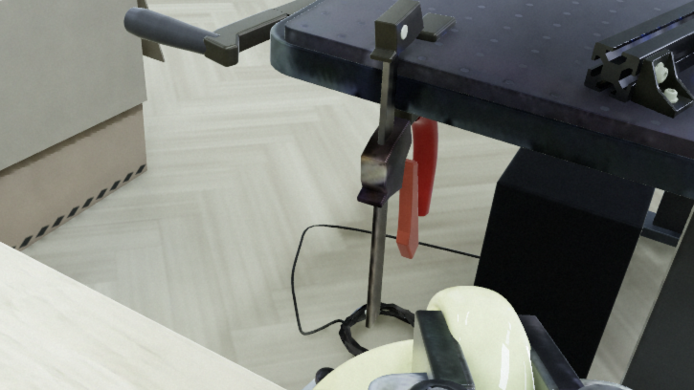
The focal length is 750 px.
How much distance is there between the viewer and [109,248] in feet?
4.93

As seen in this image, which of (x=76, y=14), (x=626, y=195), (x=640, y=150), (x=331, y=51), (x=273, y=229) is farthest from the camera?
(x=273, y=229)

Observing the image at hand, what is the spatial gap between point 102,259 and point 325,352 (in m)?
0.49

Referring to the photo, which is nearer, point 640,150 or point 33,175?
point 640,150

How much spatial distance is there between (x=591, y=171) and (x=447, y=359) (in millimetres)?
1123

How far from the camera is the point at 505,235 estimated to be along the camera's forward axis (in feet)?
3.91

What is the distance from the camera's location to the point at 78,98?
1453mm

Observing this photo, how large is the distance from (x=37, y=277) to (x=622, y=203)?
93.5 centimetres

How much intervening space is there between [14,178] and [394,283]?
74.9cm

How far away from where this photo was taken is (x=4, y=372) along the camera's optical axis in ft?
1.11

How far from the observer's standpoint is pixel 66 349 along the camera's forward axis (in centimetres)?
35.4

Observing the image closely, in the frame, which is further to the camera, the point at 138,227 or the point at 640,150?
the point at 138,227

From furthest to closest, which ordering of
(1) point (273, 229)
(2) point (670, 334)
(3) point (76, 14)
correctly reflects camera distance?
(1) point (273, 229) > (3) point (76, 14) > (2) point (670, 334)

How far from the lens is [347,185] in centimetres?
176.8

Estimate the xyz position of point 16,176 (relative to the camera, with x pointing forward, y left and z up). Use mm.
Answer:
(1397, 617, 35)

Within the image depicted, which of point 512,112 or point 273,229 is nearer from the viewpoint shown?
point 512,112

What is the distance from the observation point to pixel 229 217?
5.327 ft

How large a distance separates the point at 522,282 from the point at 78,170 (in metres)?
0.92

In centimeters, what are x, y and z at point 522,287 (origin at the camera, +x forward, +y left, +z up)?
(122.6, -28.6, -15.1)

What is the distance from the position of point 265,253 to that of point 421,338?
54.85 inches

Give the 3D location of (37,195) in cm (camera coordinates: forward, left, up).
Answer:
(146.1, 60.4, -0.1)

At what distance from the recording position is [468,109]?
0.48 metres

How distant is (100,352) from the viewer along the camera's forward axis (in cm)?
35.5
